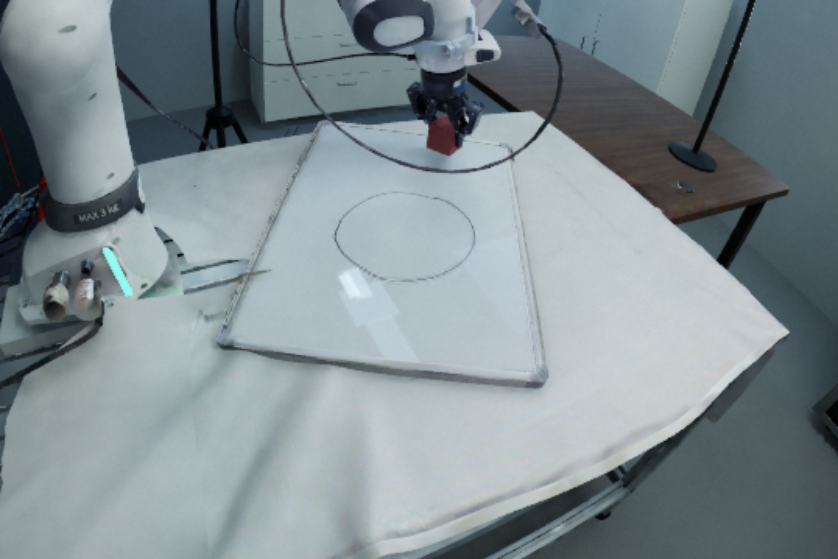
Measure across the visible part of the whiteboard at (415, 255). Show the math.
Real size: about 39.4 cm
Opposite edges: (261, 234), (532, 271)
Apparent size = sqrt((532 - 261)^2 + (271 - 234)^2) = 274 px
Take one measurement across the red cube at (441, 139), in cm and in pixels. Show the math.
Real size: about 6.9 cm
Opposite edges: (431, 122), (451, 155)
Apparent size = sqrt((451 - 431)^2 + (155 - 122)^2) = 39 px
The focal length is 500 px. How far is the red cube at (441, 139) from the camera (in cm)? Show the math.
Depth = focal length * real size / apparent size = 500 * 6.9 / 39 = 88.5 cm
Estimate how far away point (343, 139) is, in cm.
94.0
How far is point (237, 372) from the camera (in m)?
0.525
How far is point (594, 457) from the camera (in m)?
0.510
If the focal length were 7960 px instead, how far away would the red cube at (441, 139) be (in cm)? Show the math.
Depth = focal length * real size / apparent size = 7960 * 6.9 / 39 = 1408.3 cm
